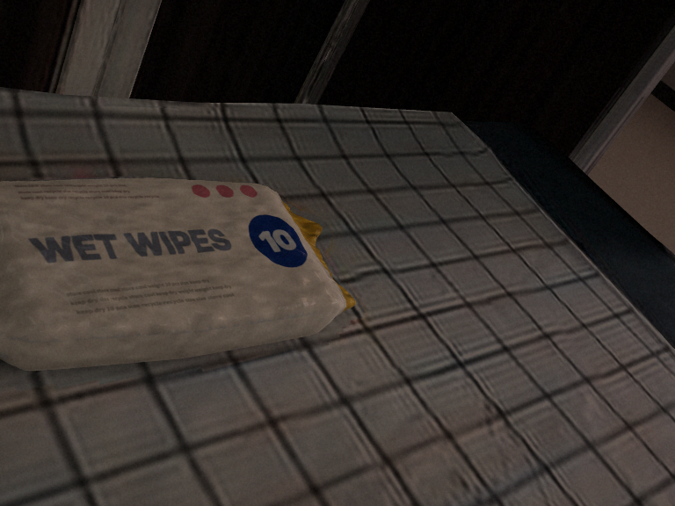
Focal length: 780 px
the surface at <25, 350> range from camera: 32 cm.
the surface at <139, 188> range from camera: 41 cm.
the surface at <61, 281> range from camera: 34 cm.
